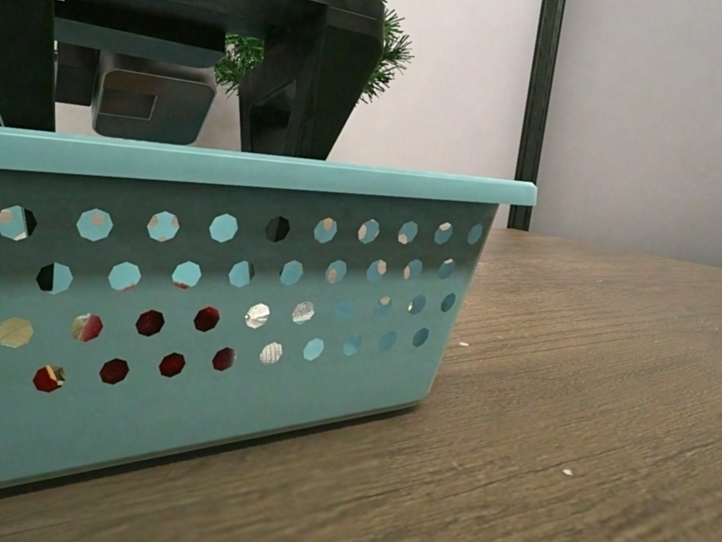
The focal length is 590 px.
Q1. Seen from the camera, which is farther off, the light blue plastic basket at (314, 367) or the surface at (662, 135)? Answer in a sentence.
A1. Of the light blue plastic basket at (314, 367) and the surface at (662, 135), the one sitting further away is the surface at (662, 135).

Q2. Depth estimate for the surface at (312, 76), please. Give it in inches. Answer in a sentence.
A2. The depth of the surface at (312, 76) is 6.1 in.

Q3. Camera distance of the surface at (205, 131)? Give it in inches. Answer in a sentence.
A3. From the viewpoint of this photo, the surface at (205, 131) is 29.6 in away.

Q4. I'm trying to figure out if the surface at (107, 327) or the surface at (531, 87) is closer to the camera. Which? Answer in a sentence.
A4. Between the surface at (107, 327) and the surface at (531, 87), the lens is nearest to the surface at (107, 327).

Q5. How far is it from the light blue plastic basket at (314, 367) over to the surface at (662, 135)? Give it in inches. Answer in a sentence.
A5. distance from the light blue plastic basket at (314, 367) to the surface at (662, 135) is roughly 35.9 in

